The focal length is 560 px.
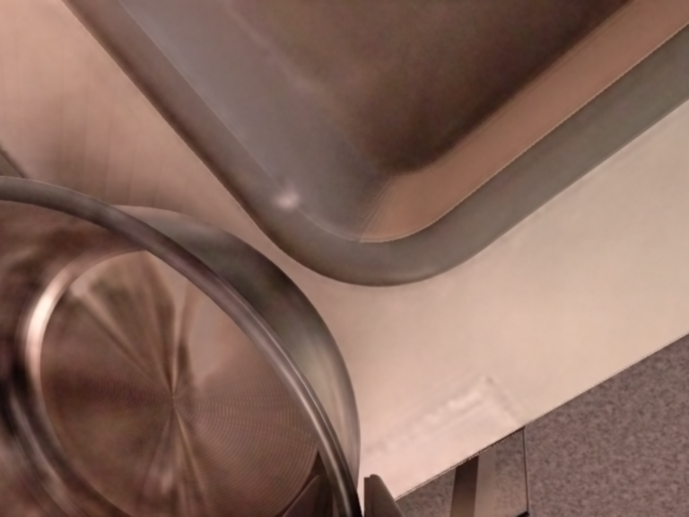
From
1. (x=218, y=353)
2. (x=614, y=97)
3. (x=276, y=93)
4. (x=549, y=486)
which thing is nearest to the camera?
(x=614, y=97)

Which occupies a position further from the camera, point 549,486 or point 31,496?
point 549,486

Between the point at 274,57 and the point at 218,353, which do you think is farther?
the point at 274,57

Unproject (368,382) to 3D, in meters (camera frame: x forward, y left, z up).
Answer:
(0.159, -0.007, -0.035)

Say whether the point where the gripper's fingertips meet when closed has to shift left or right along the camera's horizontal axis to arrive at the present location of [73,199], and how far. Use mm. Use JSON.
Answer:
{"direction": "left", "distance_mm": 40}

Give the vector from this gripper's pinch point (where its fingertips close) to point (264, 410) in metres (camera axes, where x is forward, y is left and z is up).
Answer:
(0.034, 0.020, 0.006)

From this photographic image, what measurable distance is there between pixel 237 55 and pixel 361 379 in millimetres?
105

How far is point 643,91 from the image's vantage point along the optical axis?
0.114 metres

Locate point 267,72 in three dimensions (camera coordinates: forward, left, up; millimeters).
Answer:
(186, 25, 62)

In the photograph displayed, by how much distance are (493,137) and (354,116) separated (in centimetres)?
5.7

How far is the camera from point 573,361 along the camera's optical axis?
14.1 cm

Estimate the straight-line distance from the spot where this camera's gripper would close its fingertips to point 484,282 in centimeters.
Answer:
6.3

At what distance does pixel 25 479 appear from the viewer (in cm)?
15.5

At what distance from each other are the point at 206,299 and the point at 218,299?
56mm

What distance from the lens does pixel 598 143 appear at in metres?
0.119

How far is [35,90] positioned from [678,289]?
175 millimetres

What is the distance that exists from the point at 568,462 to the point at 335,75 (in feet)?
2.733

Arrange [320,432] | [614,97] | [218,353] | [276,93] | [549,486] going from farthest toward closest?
1. [549,486]
2. [276,93]
3. [218,353]
4. [614,97]
5. [320,432]

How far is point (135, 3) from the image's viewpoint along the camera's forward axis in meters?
0.143

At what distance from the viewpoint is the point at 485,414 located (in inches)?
5.98

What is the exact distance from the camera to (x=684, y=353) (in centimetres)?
75.6

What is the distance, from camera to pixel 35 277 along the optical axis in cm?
14.4

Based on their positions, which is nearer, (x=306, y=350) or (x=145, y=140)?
(x=306, y=350)

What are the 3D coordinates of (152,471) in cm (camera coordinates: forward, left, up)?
(15.1, 5.1, -5.7)

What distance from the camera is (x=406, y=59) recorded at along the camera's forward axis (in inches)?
7.38

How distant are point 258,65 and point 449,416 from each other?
0.407 feet

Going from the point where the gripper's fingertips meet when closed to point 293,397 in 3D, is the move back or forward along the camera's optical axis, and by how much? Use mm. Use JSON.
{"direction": "back", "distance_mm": 22}
